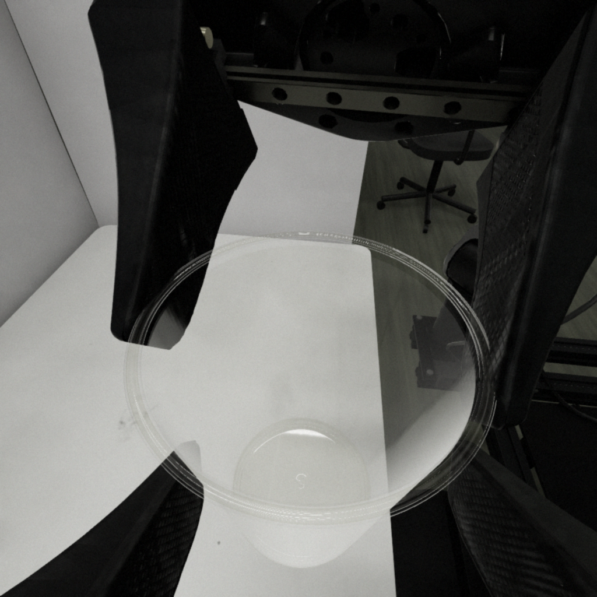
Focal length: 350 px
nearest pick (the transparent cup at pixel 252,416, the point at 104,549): The point at 104,549
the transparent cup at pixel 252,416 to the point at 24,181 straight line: 670 mm
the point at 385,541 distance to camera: 355 mm
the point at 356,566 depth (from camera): 340 mm
